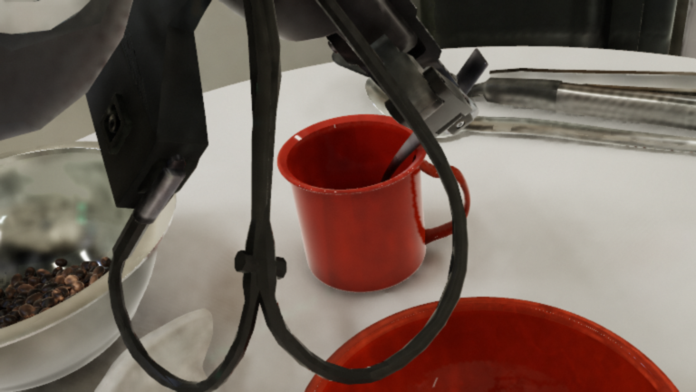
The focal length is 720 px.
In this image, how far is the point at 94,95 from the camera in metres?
0.278

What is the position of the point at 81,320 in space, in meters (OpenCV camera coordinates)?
(-0.138, 0.064, 0.374)

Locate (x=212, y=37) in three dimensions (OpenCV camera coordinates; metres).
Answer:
(-0.293, -0.342, 1.566)

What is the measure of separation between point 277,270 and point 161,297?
0.895 ft

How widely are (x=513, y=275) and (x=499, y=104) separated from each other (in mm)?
226

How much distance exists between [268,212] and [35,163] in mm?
336

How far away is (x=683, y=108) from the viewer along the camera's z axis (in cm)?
55.4

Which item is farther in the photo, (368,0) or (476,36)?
(476,36)

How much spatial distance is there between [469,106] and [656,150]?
0.915 feet

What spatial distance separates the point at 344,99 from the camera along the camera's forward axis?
2.213 ft

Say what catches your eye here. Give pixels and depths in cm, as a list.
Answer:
- spatula (618, 102): 57.5 cm
- metal utensil (474, 66): 39.7 cm

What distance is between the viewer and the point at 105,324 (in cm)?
39.3

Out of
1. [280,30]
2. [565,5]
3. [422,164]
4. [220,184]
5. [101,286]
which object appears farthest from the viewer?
[565,5]

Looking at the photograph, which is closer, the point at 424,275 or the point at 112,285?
the point at 112,285

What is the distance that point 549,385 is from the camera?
1.140 ft

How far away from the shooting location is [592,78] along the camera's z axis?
0.632m

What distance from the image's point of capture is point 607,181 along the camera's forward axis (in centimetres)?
52.0

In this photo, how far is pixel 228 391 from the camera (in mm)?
398
